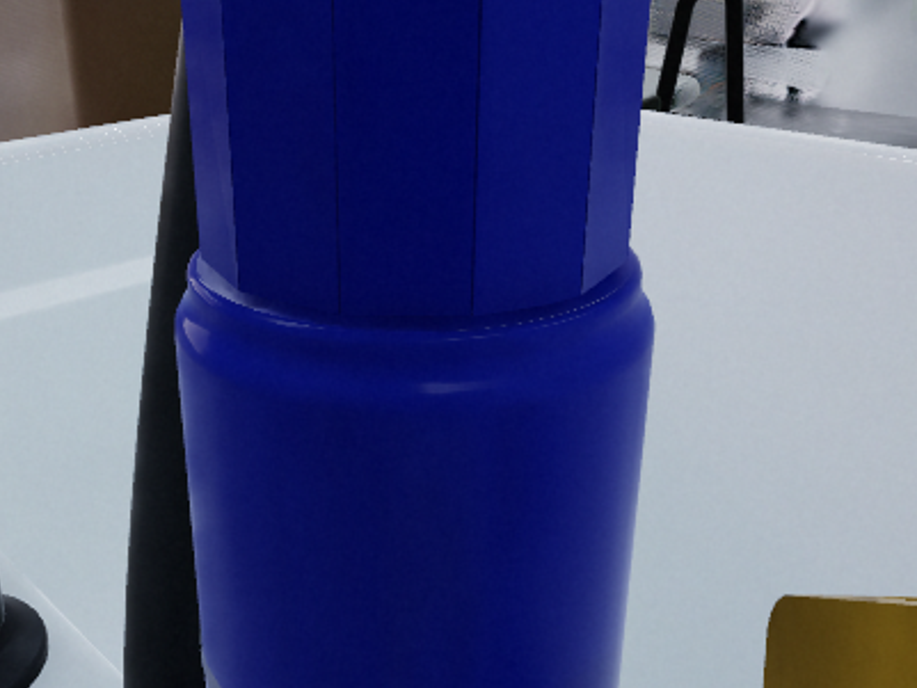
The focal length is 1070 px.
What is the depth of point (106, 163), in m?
0.867
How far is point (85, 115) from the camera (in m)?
1.591
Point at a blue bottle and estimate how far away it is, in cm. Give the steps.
Position in the image: (479, 533)
Edges: (183, 422), (646, 416)
Span in pixels = √((646 - 183)² + (422 - 416)²) = 463 px
Real span ≈ 4.0 cm
Distance = focal length · real span / span in pixels = 1070 · 4.0 / 463 = 9.2 cm
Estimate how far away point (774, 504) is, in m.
0.782
